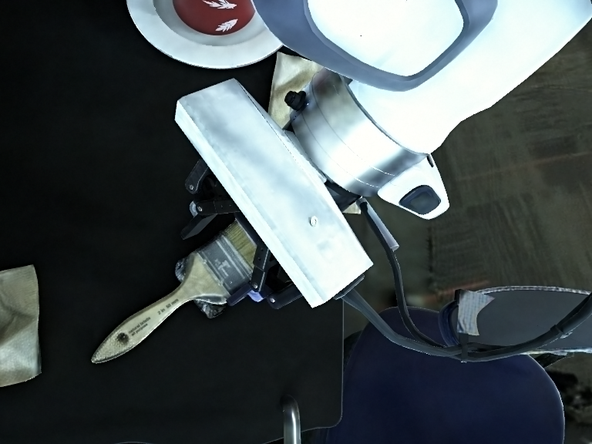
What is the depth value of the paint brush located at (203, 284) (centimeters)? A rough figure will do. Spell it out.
forty-two centimetres
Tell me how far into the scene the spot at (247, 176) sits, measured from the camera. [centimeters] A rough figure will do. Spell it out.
twenty-four centimetres
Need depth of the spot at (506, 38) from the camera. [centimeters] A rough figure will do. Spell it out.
twenty-one centimetres
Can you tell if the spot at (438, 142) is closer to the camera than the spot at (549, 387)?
yep
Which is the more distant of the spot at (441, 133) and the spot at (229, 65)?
the spot at (229, 65)
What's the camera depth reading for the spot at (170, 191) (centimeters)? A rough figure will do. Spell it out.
forty-five centimetres
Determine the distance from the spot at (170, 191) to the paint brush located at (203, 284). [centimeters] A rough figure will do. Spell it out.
ten centimetres
